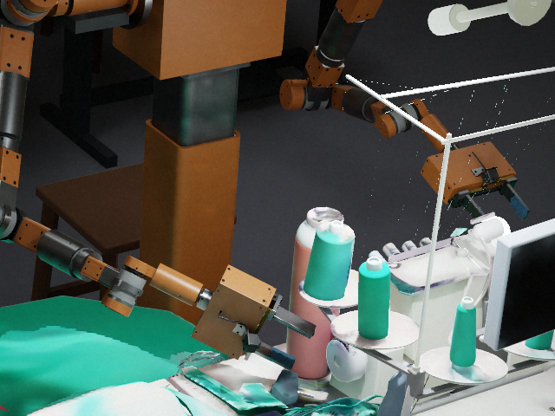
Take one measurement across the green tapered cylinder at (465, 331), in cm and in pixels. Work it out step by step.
Actual size ≈ 3.4 cm
Edge pixels: (452, 331), (476, 331)
Apparent size = 476 − 452 = 24 px
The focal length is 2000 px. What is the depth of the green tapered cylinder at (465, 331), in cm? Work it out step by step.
Depth = focal length × actual size / apparent size = 2000 × 3.4 / 24 = 283.3 cm
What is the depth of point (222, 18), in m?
3.642
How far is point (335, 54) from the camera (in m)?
3.983
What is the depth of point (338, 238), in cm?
302.4
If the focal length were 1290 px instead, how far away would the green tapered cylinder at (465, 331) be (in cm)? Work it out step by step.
Depth = focal length × actual size / apparent size = 1290 × 3.4 / 24 = 182.8 cm
